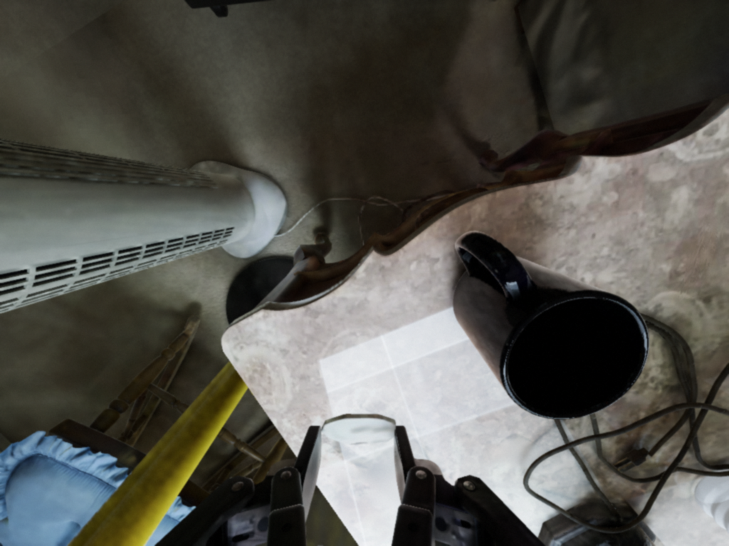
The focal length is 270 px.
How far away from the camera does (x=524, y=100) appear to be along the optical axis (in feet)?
2.245

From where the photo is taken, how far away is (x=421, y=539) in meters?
0.083

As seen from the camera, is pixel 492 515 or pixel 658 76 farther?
pixel 658 76

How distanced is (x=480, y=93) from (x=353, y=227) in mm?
471

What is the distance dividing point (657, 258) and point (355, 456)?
1.140 feet

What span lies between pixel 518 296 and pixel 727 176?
0.749ft

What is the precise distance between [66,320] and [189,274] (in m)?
0.452

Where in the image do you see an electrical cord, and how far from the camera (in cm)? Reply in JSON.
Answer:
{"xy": [658, 325], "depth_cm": 24.4}

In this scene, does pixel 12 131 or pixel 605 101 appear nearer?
pixel 605 101

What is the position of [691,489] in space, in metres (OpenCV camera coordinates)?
(0.376, 0.249, 0.308)

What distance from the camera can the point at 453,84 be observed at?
675 mm

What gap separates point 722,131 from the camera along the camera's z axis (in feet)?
0.673

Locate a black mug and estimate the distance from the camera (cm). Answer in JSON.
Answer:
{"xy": [541, 338], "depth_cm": 22.2}

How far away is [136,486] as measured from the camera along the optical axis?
11.89 inches

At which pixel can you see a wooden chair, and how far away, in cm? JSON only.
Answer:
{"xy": [80, 436], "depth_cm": 51.4}

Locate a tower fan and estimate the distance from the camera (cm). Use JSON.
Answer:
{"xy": [98, 198], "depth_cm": 29.8}

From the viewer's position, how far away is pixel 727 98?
205 mm

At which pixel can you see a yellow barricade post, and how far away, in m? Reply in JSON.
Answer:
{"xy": [117, 525], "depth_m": 0.269}

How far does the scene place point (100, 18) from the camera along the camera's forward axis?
2.101ft

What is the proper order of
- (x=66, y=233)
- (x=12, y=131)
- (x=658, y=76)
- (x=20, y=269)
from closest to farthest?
(x=20, y=269)
(x=66, y=233)
(x=658, y=76)
(x=12, y=131)

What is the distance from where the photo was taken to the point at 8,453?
45.9 centimetres

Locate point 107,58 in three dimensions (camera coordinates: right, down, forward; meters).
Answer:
(-0.635, -0.531, 0.663)
